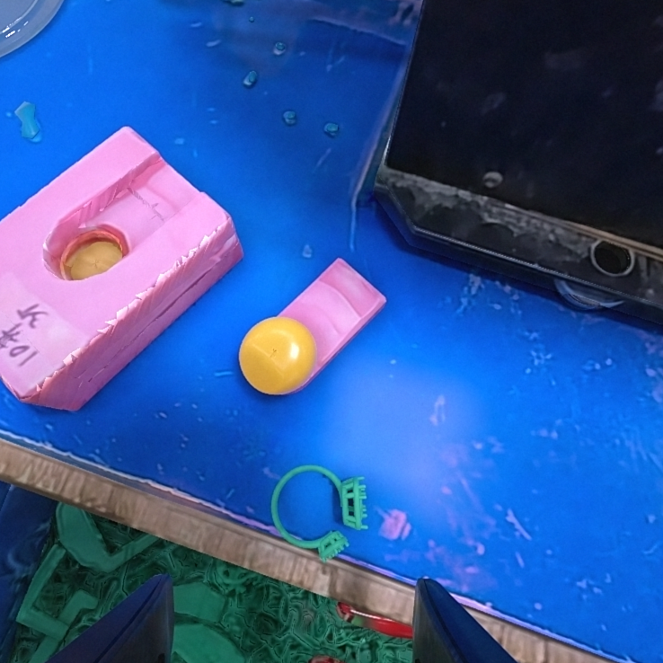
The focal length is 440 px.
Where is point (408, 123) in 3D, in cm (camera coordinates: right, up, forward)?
(2.1, 5.7, 11.9)

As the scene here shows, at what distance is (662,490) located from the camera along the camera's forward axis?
0.430 ft

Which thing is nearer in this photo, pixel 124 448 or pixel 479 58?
pixel 479 58

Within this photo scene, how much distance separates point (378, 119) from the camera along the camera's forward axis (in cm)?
16.2

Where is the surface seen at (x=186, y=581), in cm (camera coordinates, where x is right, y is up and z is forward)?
(-7.1, -12.2, 21.8)

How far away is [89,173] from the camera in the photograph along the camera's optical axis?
0.121 metres

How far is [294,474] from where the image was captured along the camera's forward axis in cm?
12.6

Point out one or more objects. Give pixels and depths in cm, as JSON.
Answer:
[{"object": "pink mold", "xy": [89, 225], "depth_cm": 12.3}, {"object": "small pink block", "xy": [281, 356], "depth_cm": 11.5}]

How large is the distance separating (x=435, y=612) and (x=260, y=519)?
0.063 m

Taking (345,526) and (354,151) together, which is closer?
(345,526)

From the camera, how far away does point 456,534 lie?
0.413 feet

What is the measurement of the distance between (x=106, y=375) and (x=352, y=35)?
0.514ft

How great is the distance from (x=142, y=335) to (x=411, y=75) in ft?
0.328

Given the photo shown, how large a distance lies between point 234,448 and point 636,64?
0.131 meters

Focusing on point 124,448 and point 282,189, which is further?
point 282,189

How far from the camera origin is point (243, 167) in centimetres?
15.4

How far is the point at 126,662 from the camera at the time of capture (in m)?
0.062

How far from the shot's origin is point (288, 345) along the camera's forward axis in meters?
0.116
